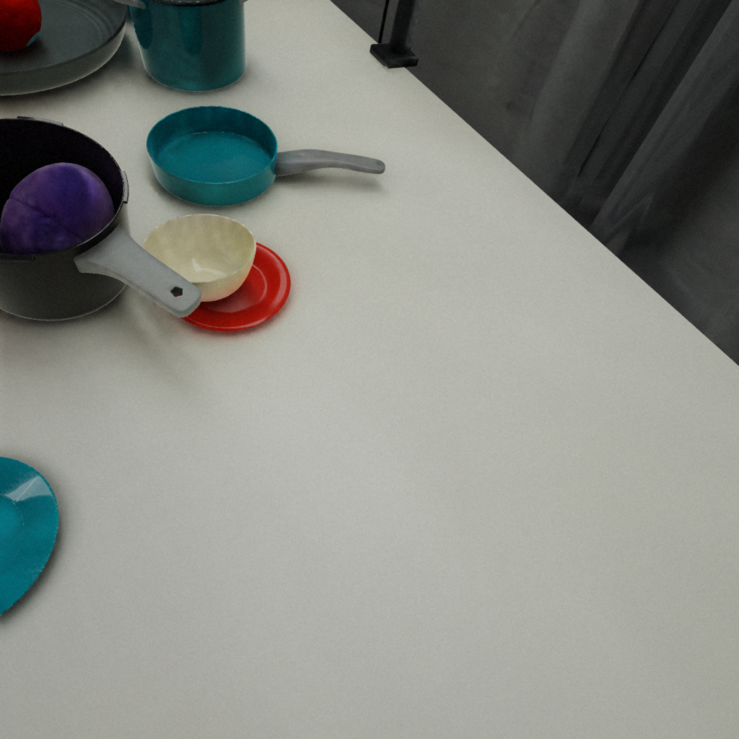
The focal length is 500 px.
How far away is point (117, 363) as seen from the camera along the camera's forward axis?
0.353 m

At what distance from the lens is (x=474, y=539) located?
12.58 inches

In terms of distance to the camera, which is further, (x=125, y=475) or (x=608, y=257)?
(x=608, y=257)

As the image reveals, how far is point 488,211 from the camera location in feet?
1.616

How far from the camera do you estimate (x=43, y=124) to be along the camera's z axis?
0.338m

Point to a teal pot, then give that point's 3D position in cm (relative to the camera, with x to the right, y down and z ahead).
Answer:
(207,32), at (-15.7, -32.8, 48.8)

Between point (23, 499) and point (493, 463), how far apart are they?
294mm

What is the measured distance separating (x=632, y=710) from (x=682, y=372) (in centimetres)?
25.7

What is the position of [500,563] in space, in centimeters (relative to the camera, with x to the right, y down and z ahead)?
(8.2, 12.1, 31.4)

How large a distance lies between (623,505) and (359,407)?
194mm

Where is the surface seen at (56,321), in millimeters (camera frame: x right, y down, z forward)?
(-227, -35, 365)

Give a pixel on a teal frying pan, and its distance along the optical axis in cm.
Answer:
(189, 169), 46.6 cm

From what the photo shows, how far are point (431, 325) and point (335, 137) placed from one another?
0.252 meters

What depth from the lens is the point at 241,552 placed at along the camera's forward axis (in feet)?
0.976

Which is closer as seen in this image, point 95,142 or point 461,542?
point 461,542

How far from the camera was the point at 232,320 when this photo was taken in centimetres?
37.8

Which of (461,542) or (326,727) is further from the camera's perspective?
(461,542)

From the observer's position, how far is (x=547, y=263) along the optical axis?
0.464 meters

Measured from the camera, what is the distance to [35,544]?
0.280m
